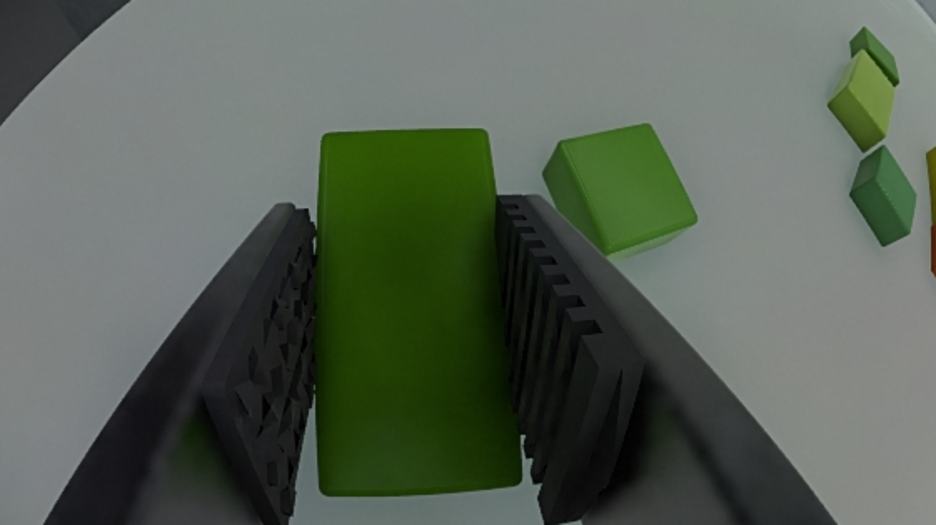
vertical distance from gripper axis to the small green block @ (876, 179) (end-effector frame) (cm)? No need to be exact. Write numbers in words.
up by one centimetre
Is the long light green block @ (865, 119) on the left or right of the gripper as seen in the photo?
right
What's the left-right separation from the fingertips to the small green block @ (876, 179) (cm)? No need to be exact. Write numbers in words.
right by seventeen centimetres
Estimate how far from the lens the small green block @ (876, 179) is. Measure in cm. No need to be exact. Write numbers in words.
ten centimetres
would 7 centimetres of forward travel leave the gripper short of the long light green block @ (865, 119)
no
